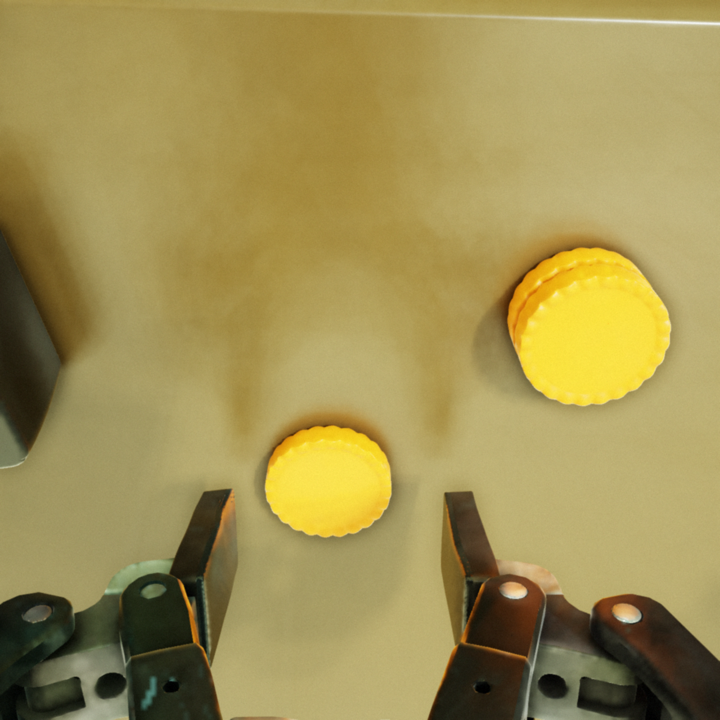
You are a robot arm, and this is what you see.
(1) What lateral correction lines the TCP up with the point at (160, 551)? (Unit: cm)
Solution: left 5.1
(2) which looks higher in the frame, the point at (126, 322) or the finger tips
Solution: the point at (126, 322)
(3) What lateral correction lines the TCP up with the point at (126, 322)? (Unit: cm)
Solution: left 4.9
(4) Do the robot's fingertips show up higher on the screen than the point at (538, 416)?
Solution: no
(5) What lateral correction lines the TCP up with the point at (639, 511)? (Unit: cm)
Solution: right 8.1
